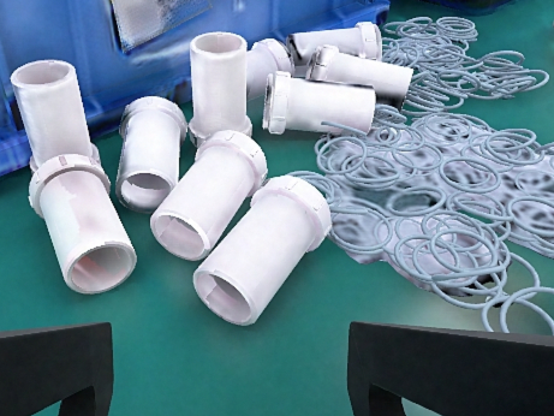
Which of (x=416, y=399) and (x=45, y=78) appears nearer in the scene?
(x=416, y=399)

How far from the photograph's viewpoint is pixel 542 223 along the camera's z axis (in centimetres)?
21.3

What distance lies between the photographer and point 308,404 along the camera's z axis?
5.98 inches

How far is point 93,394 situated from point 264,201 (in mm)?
103

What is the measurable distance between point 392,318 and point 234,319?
0.05 meters

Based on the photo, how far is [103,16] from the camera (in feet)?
0.76

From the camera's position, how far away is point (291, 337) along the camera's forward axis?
0.17 metres

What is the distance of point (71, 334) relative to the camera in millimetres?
74

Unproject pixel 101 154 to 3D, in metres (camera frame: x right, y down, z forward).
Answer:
(-0.084, -0.026, 0.240)

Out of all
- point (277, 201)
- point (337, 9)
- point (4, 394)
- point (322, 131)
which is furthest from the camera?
point (337, 9)

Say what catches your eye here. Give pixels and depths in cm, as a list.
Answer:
- white fitting (287, 225): 17.2 cm

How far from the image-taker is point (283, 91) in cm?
23.8

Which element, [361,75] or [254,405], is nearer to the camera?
[254,405]

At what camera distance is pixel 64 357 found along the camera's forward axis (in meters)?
0.07

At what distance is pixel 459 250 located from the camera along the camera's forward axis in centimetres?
19.8

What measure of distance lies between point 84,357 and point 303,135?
195 millimetres

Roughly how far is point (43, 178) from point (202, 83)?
7.9 cm

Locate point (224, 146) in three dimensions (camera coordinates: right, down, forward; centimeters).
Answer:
(-2.1, -2.4, 20.1)
